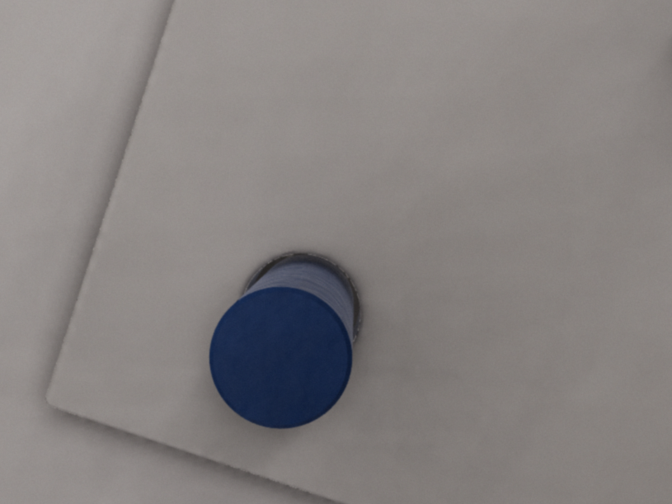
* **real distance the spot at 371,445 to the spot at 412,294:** 2.3 centimeters
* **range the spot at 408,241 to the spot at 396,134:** 1.5 centimeters
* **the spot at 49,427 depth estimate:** 15.3 centimeters
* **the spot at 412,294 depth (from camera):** 13.6 centimeters
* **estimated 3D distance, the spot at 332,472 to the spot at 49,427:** 4.8 centimeters
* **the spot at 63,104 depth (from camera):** 14.9 centimeters
